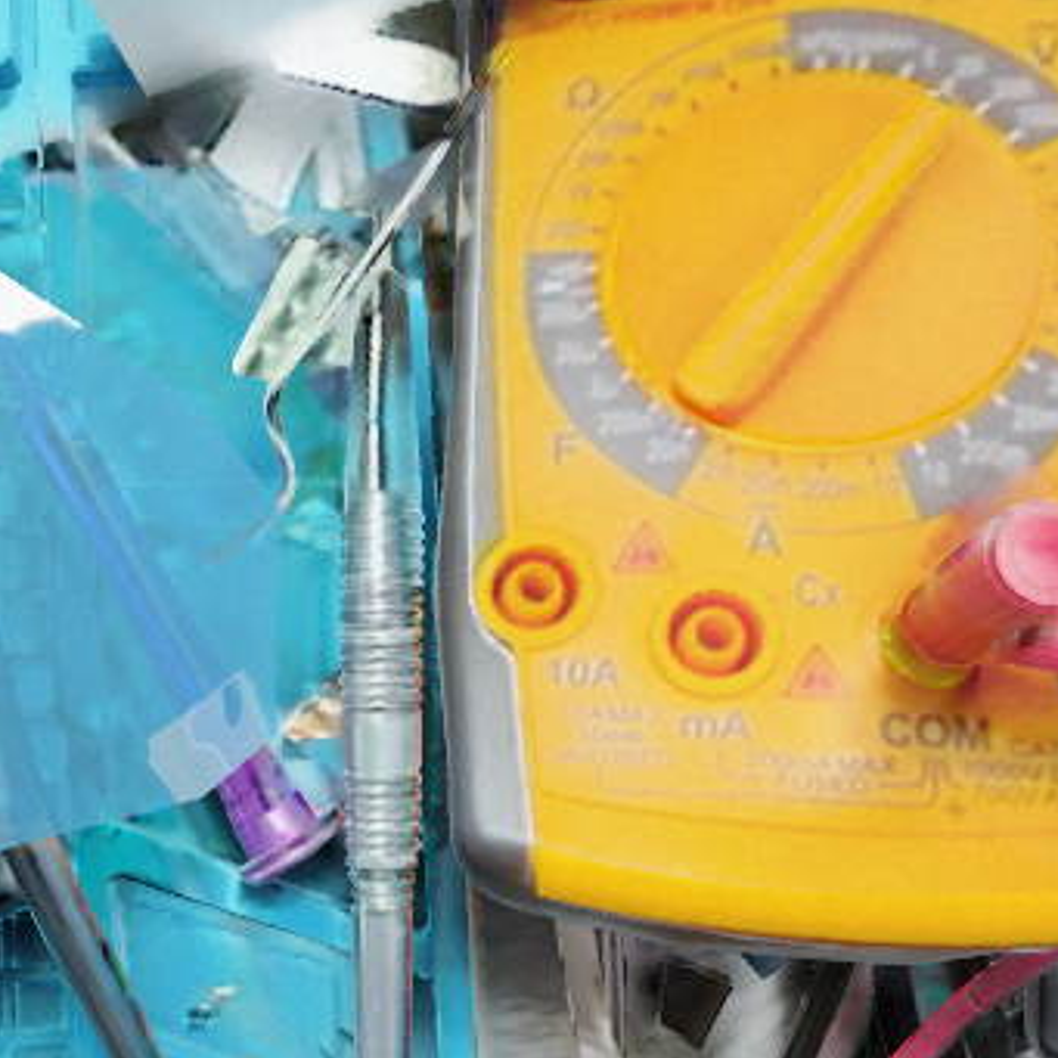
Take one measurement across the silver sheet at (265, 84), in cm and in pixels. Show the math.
Real span: about 3.9 cm
Edges: (158, 114), (456, 32)
Apparent span = sqrt((456 - 158)^2 + (114 - 32)^2) = 309 px
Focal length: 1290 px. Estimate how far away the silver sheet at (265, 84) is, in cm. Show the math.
Depth = focal length * real span / apparent span = 1290 * 3.9 / 309 = 16.3 cm
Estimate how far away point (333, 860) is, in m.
0.173
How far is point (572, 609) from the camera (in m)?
0.136
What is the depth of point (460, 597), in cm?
14.1
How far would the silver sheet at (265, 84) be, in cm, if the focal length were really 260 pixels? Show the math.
Depth = focal length * real span / apparent span = 260 * 3.9 / 309 = 3.3 cm
